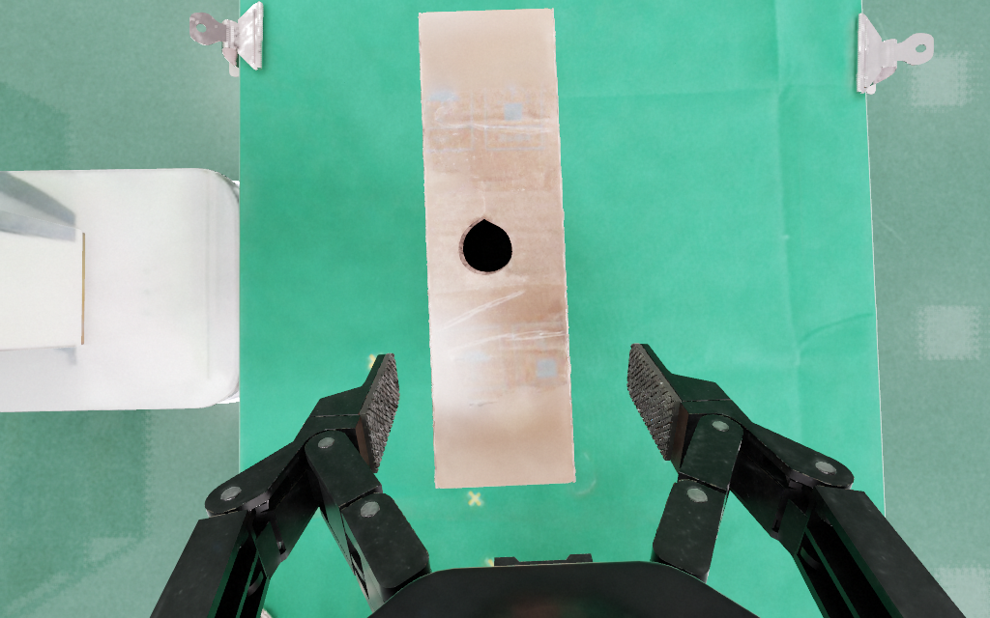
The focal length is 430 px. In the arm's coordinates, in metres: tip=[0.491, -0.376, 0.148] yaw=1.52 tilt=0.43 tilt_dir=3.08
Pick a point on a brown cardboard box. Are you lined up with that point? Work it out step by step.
Brown cardboard box: at (474, 231)
Where the gripper would land: (499, 336)
Gap right in the image: about -0.014 m
Gap up in the image: about 0.055 m
Image right, in the arm's axes = (cos(yaw), sin(yaw)) = (cos(1.52), sin(1.52)) = (0.051, 0.999)
Image up, in the arm's axes = (-sin(yaw), cos(yaw)) = (-0.999, 0.051)
Move = gap right * image right + gap up * image up = -0.014 * (0.051, 0.999) + 0.055 * (-0.999, 0.051) = (-0.056, -0.011) m
Target = tip + move = (0.491, -0.376) + (-0.056, -0.011) = (0.435, -0.387) m
Length of the move = sqrt((-0.056)^2 + (-0.011)^2) = 0.057 m
Lined up (within 0.02 m)? 0.057 >= 0.02, so no
